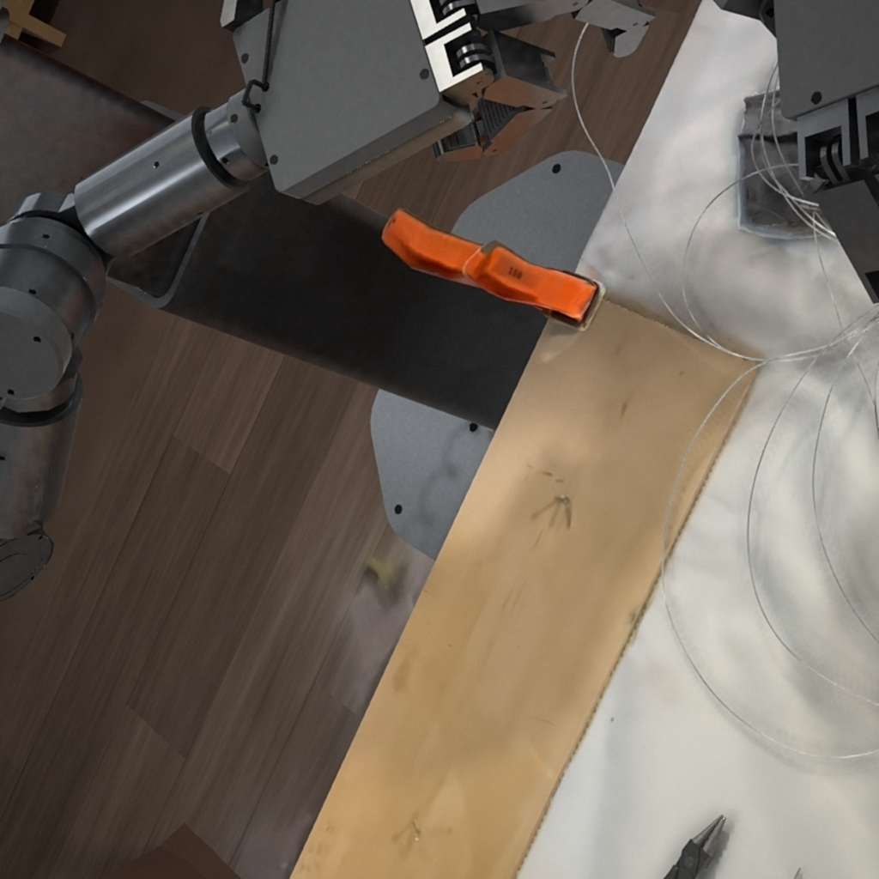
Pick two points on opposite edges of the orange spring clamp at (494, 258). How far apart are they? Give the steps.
Actual span ≈ 3.2 cm
Edge pixels: (484, 289), (501, 242)
Span in pixels = √((501 - 484)² + (289 - 242)²) = 50 px
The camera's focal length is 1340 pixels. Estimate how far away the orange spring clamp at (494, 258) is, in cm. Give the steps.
Distance from the camera = focal length · actual span / span in pixels = 1340 · 3.2 / 50 = 85.8 cm
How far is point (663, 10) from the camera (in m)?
2.050
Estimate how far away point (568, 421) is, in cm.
82.6
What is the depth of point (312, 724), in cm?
218.7
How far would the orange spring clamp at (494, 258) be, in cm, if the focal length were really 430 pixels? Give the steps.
Distance from the camera = focal length · actual span / span in pixels = 430 · 3.2 / 50 = 27.5 cm
